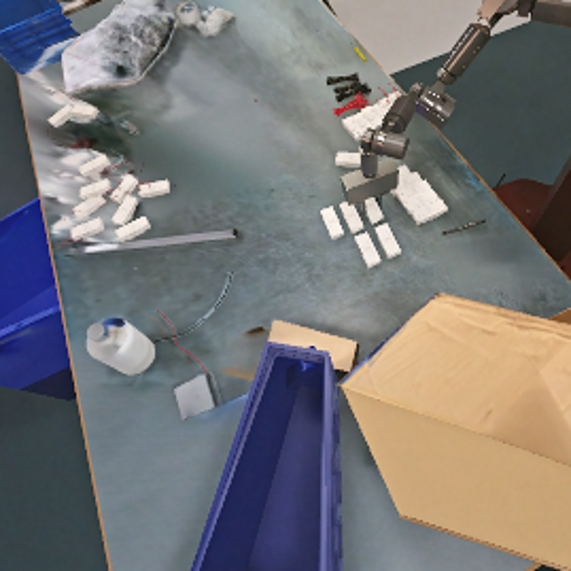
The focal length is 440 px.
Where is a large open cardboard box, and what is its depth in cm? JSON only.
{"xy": [555, 412], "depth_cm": 72.0}
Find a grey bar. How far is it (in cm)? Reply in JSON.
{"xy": [100, 247], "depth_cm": 135.4}
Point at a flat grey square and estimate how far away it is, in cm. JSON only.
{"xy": [192, 398], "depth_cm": 111.1}
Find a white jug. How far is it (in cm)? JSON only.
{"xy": [128, 359], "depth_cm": 107.5}
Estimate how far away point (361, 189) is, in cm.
114.8
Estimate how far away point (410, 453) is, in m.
0.720
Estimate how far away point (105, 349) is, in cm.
101.8
